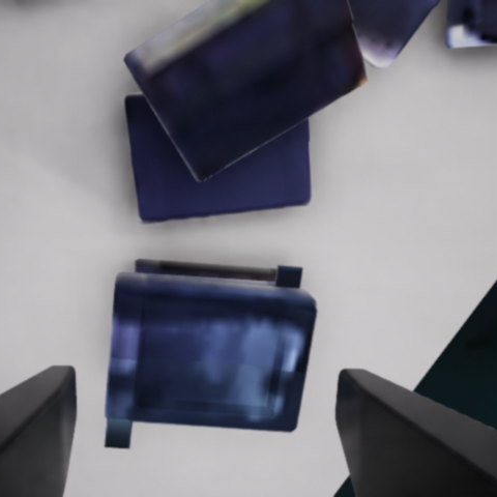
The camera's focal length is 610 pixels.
Along the gripper's forward direction, how far do the fingertips have left to the spot at pixel (311,493)? Give it in cm. Digits only.
7.6

State the gripper-frame displacement from the fingertips to the spot at pixel (48,8). Give it in cm.
3.8 to the left, then 7.3 up, then 7.1 forward

Vertically, in the gripper's view, how far is the spot at pixel (325,243) from the jaws' center line? Give it in cm.
0.9 up

